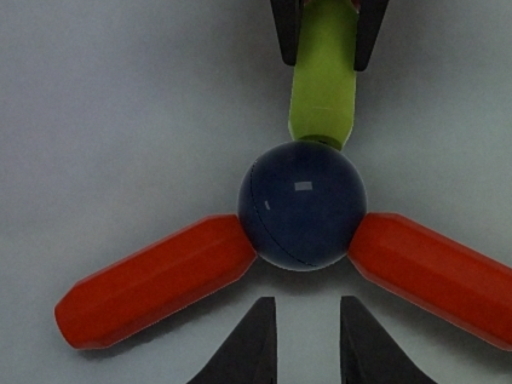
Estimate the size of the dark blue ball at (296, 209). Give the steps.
True size ≈ 3.3 cm
Endpoints: (270, 262), (330, 146)
Size in the image = √((330 - 270)² + (262 - 146)²) = 131 px
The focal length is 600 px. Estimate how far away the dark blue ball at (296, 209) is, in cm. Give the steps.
Distance = focal length × true size / size in the image = 600 × 3.3 / 131 = 15.1 cm
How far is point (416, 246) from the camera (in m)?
0.14
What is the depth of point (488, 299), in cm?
13.8
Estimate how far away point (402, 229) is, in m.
0.15
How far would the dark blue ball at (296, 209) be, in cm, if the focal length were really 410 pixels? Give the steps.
Distance = focal length × true size / size in the image = 410 × 3.3 / 131 = 10.3 cm
